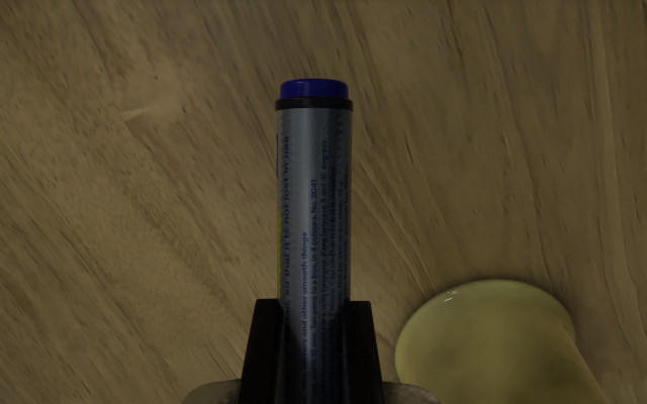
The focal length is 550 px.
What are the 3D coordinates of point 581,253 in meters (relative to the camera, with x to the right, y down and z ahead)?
(0.128, 0.025, 0.272)

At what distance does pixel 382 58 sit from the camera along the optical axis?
22.7 cm

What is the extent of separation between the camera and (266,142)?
24.4 cm

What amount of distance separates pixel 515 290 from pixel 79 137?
0.218 m

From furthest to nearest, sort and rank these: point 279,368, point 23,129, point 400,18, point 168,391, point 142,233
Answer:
point 168,391 > point 142,233 > point 23,129 > point 400,18 > point 279,368

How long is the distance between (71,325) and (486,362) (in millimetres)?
211

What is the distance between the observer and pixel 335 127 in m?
0.126

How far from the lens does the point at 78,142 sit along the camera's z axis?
243 millimetres

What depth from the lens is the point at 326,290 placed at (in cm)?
12.7

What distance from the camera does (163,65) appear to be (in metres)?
0.227

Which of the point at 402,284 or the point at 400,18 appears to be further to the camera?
the point at 402,284

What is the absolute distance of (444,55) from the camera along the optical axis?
0.742 ft

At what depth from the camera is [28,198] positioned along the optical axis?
0.840ft

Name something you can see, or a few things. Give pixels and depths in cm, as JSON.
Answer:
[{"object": "blue marker", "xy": [299, 154], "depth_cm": 12.5}]

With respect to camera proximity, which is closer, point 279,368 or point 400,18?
point 279,368

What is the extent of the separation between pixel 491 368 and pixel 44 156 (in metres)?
0.217

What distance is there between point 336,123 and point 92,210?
175 mm

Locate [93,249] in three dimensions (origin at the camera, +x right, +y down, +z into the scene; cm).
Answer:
(-11.3, 2.3, 27.0)
